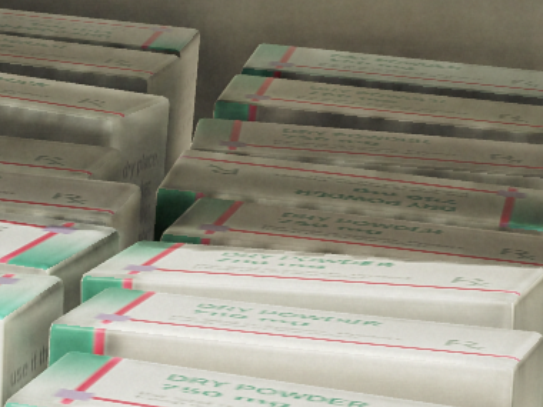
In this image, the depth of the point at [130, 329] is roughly 495 millimeters.
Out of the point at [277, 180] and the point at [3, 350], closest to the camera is the point at [3, 350].
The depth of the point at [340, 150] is 639 millimeters.
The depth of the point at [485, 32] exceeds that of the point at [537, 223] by 178 millimeters.
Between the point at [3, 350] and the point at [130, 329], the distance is 20 millimeters.
